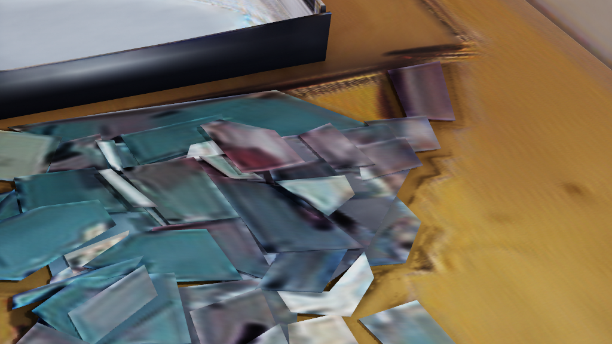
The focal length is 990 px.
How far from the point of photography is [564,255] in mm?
474

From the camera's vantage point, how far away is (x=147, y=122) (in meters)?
0.54

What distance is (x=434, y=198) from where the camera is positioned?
0.50m

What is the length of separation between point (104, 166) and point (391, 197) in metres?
0.15

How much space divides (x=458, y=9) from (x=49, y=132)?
0.921 ft

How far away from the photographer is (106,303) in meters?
0.42

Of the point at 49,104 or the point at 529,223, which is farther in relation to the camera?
the point at 49,104

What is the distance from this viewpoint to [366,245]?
18.43 inches

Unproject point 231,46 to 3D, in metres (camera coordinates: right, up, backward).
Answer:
(-0.042, 0.071, -0.564)

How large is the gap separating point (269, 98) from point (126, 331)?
192mm

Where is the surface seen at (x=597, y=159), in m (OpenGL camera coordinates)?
(0.156, 0.007, -0.533)

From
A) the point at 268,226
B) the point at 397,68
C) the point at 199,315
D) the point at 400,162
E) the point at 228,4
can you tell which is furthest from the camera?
the point at 228,4

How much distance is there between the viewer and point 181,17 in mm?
630

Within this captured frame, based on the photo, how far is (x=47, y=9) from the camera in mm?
632

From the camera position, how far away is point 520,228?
1.602ft

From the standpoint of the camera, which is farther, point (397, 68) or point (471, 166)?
point (397, 68)

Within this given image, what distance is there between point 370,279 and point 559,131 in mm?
168
